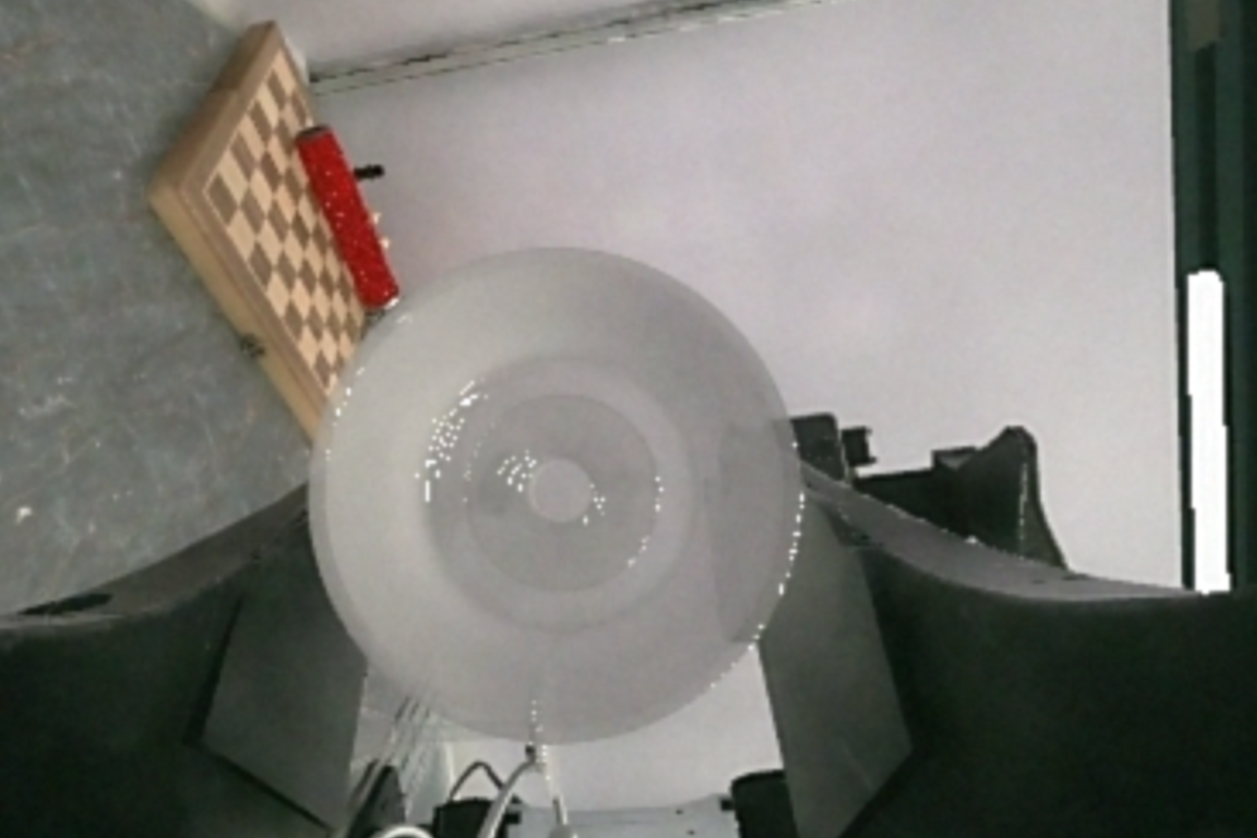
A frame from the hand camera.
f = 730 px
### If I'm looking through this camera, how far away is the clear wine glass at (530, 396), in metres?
0.172 m.

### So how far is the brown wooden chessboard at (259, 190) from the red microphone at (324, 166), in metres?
0.097 m.

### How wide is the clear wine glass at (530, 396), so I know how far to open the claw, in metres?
0.067 m.

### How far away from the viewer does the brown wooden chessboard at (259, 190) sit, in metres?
0.602 m.

